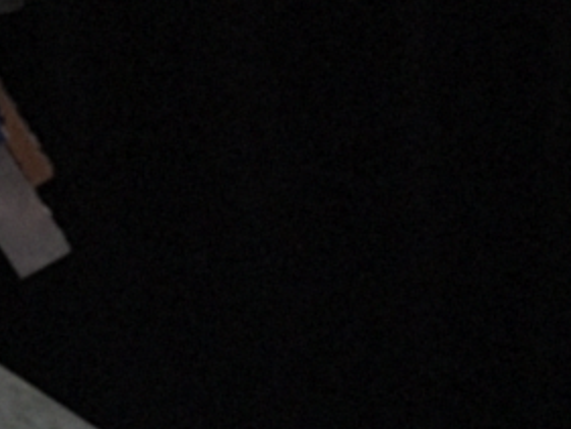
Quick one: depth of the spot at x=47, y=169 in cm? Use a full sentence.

Looking through the camera, the spot at x=47, y=169 is about 96.2 centimetres away.

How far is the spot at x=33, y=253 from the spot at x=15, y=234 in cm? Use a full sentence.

A straight line from the spot at x=33, y=253 to the spot at x=15, y=234 would be 1.1 centimetres long.

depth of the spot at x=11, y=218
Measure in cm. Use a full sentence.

The range from the camera to the spot at x=11, y=218 is 87.7 centimetres.

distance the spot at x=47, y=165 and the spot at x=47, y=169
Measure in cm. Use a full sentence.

Measured point to point, the spot at x=47, y=165 and the spot at x=47, y=169 are 0.3 centimetres apart.

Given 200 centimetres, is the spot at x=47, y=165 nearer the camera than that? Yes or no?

Yes.

